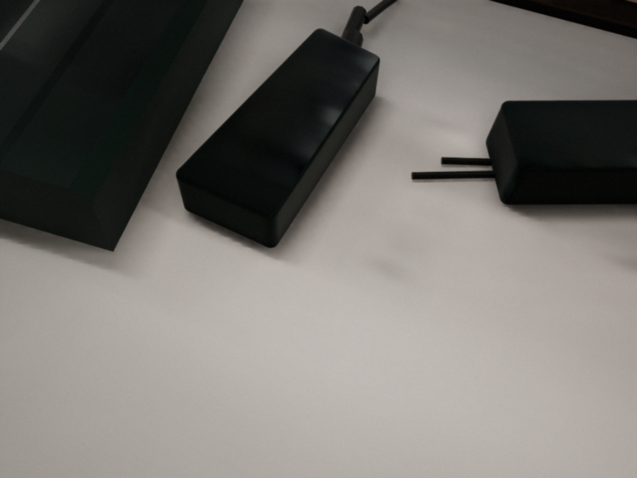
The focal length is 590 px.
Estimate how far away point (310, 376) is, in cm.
24.2
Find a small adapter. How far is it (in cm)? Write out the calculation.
Location: (596, 166)
Opposite edges: (561, 100), (561, 204)
Size in the image = 204 - 100 = 104 px
True size ≈ 5.2 cm
Depth = focal length × true size / size in the image = 590 × 5.2 / 104 = 29.5 cm
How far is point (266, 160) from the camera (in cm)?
27.0
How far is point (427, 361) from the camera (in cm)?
24.6
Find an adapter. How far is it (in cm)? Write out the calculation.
Location: (255, 192)
Opposite edges: (240, 105), (330, 164)
Size in the image = √((330 - 240)² + (164 - 105)²) = 108 px
True size ≈ 5.2 cm
Depth = focal length × true size / size in the image = 590 × 5.2 / 108 = 28.4 cm
